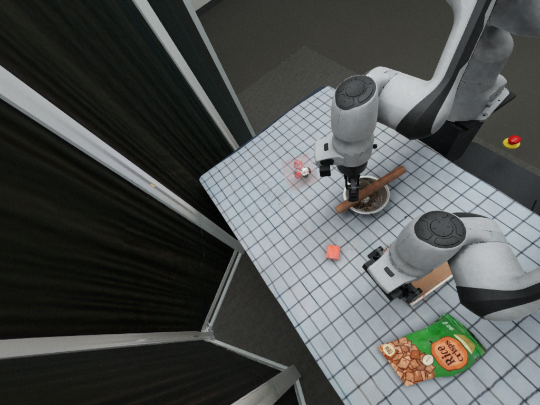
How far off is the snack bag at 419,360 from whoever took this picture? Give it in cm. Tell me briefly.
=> 56.7cm, roughly.
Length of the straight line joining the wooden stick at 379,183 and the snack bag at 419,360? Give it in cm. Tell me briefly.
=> Best guess: 46.5cm.
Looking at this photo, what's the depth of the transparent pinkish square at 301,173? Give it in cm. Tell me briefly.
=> Somewhere near 83.2cm.
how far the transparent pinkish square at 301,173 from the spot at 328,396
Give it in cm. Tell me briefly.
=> I'd say 109.3cm.
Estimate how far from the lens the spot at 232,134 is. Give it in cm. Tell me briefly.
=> Close to 135.9cm.
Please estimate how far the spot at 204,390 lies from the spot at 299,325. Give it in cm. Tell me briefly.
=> I get 33.6cm.
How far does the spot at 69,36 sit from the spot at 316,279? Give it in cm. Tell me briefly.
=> It's about 92.7cm.
